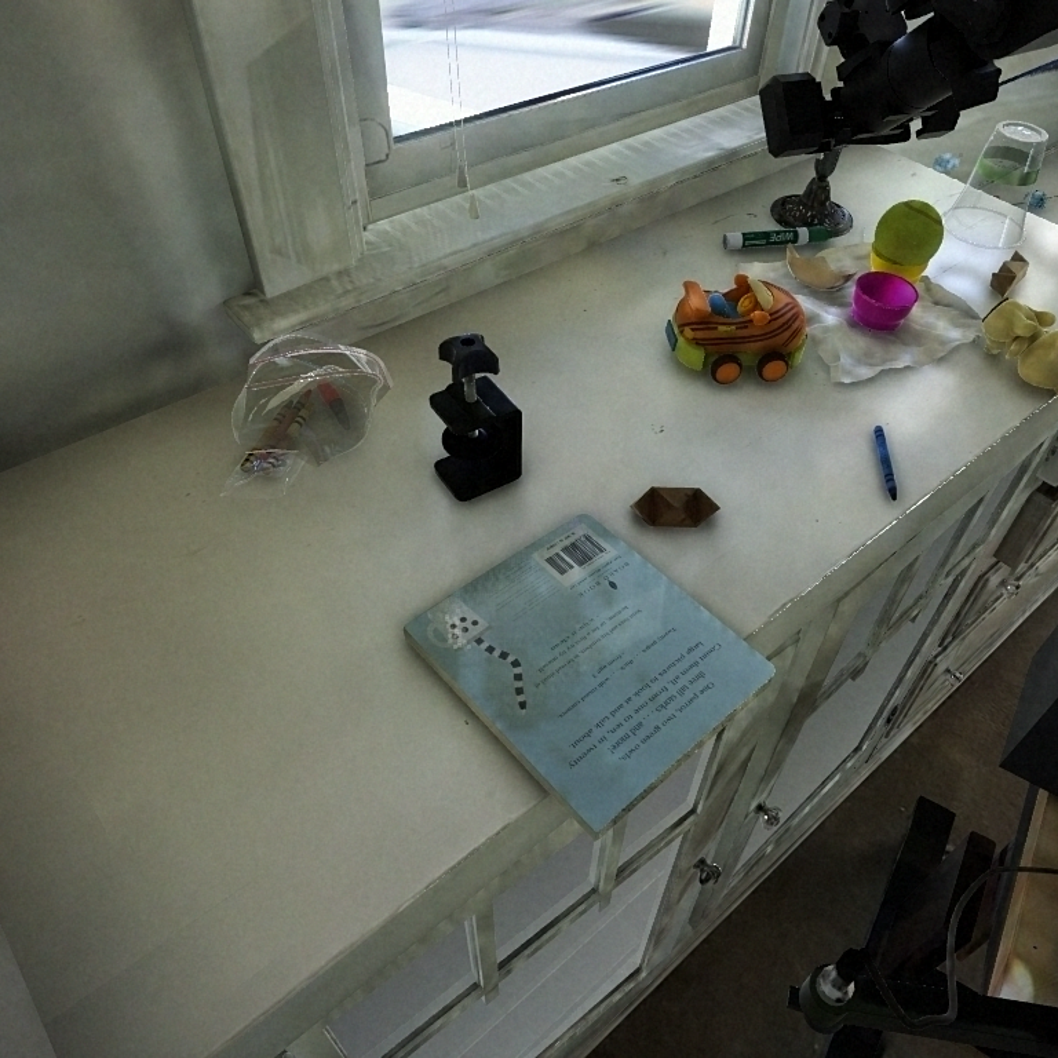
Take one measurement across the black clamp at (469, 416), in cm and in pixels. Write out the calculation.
Real size ≈ 5.8 cm
Edge pixels: (441, 419), (521, 413)
Size in the image = sqrt((521 - 441)^2 + (419 - 413)^2) = 80 px
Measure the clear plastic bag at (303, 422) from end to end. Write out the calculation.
Real size ≈ 12.6 cm
Edge pixels: (278, 497), (332, 340)
Size in the image = sqrt((332 - 278)^2 + (497 - 340)^2) = 166 px
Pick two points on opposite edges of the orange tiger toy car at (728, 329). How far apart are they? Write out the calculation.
Real size ≈ 12.2 cm
Edge pixels: (665, 333), (805, 325)
Size in the image = sqrt((805 - 665)^2 + (333 - 325)^2) = 140 px
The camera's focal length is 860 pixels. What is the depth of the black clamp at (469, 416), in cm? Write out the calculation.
Depth = focal length * real size / size in the image = 860 * 5.8 / 80 = 62.4 cm
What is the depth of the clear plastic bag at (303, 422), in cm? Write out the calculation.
Depth = focal length * real size / size in the image = 860 * 12.6 / 166 = 65.3 cm
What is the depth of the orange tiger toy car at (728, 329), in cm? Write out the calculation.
Depth = focal length * real size / size in the image = 860 * 12.2 / 140 = 74.9 cm
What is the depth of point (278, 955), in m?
0.429
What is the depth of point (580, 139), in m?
0.882
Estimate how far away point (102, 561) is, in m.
0.590
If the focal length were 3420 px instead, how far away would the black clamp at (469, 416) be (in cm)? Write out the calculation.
Depth = focal length * real size / size in the image = 3420 * 5.8 / 80 = 247.9 cm
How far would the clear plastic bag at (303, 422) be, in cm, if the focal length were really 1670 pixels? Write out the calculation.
Depth = focal length * real size / size in the image = 1670 * 12.6 / 166 = 126.8 cm
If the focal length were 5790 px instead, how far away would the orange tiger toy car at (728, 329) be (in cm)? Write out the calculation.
Depth = focal length * real size / size in the image = 5790 * 12.2 / 140 = 504.6 cm
